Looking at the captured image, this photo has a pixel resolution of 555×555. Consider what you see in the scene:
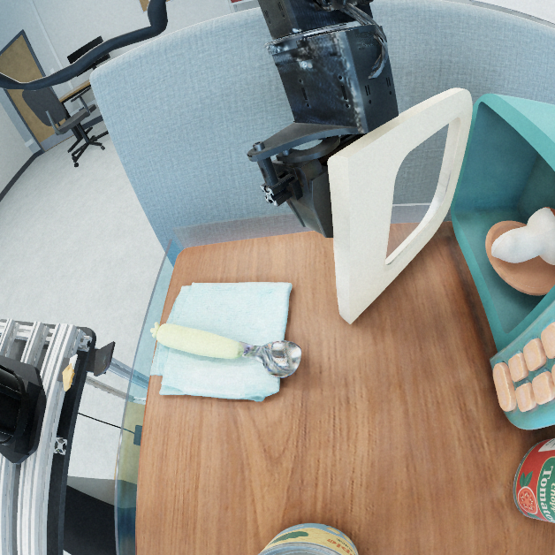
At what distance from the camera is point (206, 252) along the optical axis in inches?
12.53

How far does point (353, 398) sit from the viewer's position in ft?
0.660

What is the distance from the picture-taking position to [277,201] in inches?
5.33

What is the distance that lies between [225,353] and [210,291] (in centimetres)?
7.3

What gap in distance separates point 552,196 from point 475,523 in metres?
0.281

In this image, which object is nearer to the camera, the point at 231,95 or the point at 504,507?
the point at 504,507

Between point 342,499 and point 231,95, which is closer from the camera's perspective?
point 342,499

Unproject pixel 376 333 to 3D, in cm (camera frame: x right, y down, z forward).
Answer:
(8.0, 4.6, 22.6)

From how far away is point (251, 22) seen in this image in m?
0.212

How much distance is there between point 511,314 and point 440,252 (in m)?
0.095

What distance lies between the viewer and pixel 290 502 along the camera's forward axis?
0.165 metres

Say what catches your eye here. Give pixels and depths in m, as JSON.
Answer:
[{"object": "tomato can", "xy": [553, 468], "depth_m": 0.092}, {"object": "spoon", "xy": [173, 336], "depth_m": 0.239}]

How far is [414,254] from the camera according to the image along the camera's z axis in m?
0.255

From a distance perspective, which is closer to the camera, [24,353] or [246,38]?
[246,38]

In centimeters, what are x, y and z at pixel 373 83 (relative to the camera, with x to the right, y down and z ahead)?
(3.8, -8.0, 9.7)

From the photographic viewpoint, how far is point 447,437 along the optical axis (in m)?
0.166

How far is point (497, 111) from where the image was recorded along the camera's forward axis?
0.140 metres

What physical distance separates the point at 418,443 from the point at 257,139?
1.087 ft
